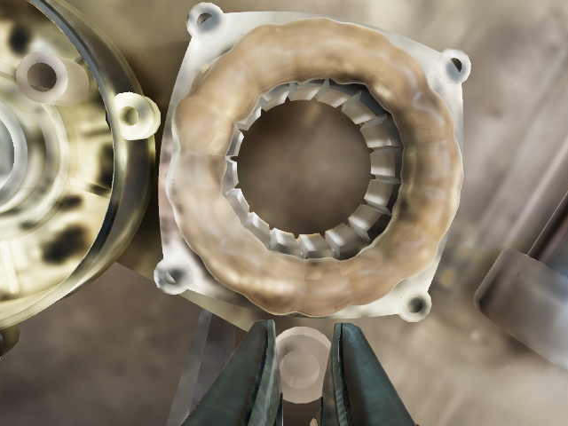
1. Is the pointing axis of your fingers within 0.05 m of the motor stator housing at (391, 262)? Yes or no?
yes
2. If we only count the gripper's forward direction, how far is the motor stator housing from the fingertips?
Around 0.041 m forward.
